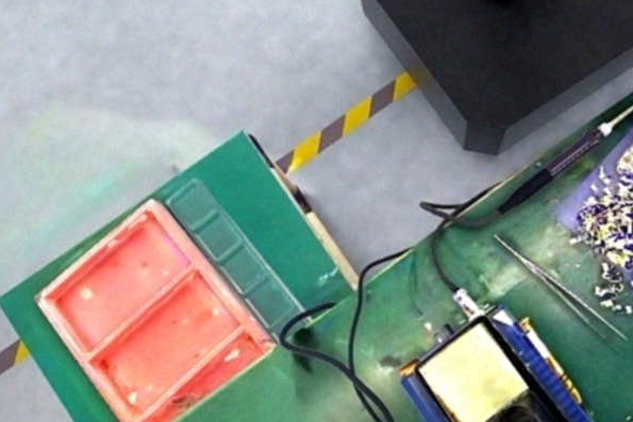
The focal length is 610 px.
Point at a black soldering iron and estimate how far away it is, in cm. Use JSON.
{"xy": [554, 170], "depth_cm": 69.0}
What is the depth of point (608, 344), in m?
0.65
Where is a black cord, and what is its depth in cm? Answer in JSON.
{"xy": [496, 213], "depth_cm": 68.8}
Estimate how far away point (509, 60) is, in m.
1.39
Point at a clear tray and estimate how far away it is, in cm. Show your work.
Location: (238, 259)
Edges: (220, 273), (254, 246)
Size in the image = sqrt((254 - 220)^2 + (273 - 246)^2) = 43 px
Physical size: about 7.1 cm
Distance from the camera = focal length * physical size / size in the image = 610 * 7.1 / 43 = 100.7 cm
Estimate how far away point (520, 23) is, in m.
1.41
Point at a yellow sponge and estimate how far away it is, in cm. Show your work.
Location: (481, 388)
Edges: (448, 345), (496, 413)
Size in the image = sqrt((496 - 448)^2 + (413 - 345)^2) = 83 px
Physical size: about 7.0 cm
Distance from the camera = focal length * physical size / size in the image = 610 * 7.0 / 83 = 51.4 cm
